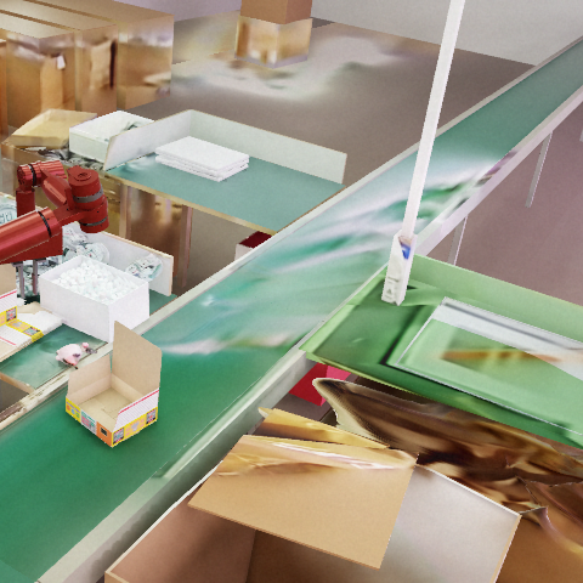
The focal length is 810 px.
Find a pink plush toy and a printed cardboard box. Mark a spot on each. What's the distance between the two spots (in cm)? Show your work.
Pink plush toy: pixel (63, 354), depth ≈ 206.2 cm
Printed cardboard box: pixel (135, 367), depth ≈ 193.2 cm
Offset across the image ≈ 20.4 cm
Depth offset = 206.2 - 193.2 = 13.0 cm
Total distance = √(offset across the image² + depth offset²) = √(20.4² + 13.0²) = 24.2 cm
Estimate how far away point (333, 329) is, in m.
2.38
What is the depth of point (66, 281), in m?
2.23
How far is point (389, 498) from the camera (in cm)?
178.6
